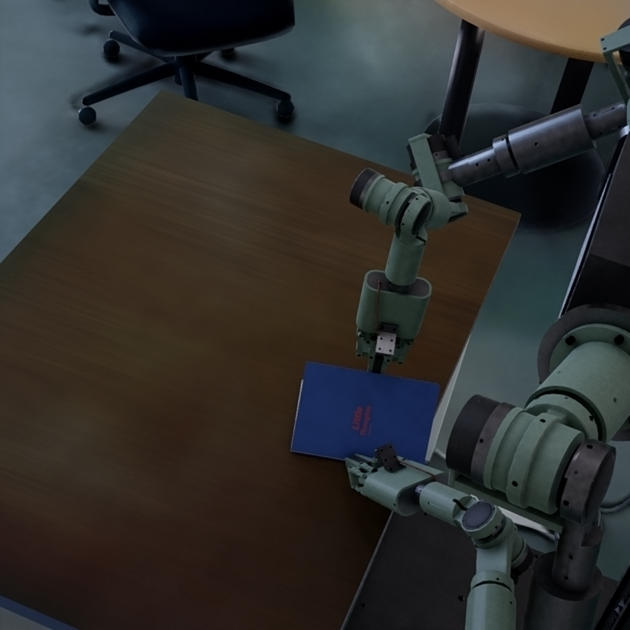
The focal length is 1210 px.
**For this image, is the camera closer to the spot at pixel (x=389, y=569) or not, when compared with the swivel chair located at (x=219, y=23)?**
yep

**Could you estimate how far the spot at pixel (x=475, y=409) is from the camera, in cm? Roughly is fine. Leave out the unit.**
122

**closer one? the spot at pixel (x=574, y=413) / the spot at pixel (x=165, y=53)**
spot at pixel (x=574, y=413)

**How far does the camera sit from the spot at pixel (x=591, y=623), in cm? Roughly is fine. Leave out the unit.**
127

